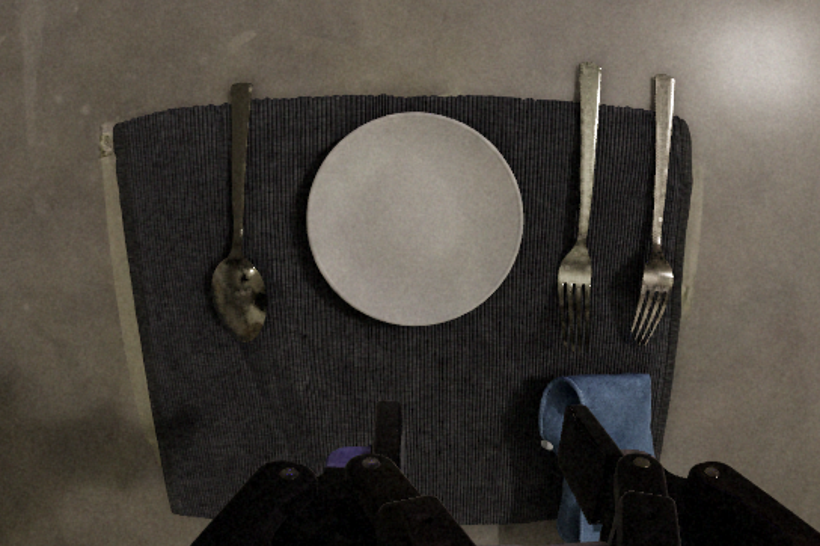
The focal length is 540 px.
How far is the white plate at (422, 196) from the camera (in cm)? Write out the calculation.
Physical span ≈ 13.9 cm
Edge pixels: (305, 218), (522, 218)
Span in the image = 522 - 305 = 217 px
Depth = focal length × physical span / span in the image = 540 × 13.9 / 217 = 34.6 cm
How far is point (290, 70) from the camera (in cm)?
31.7
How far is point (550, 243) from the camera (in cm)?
35.5
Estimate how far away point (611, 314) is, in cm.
37.2
